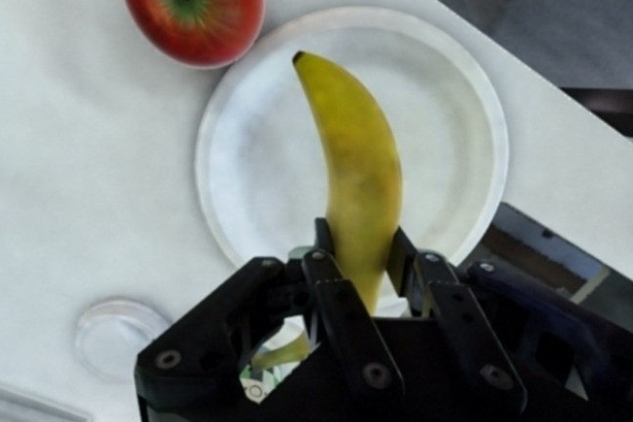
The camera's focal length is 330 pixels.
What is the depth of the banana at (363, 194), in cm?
14.9
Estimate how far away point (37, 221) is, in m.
0.26
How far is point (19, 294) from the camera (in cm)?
28.5
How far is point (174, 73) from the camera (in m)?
0.23
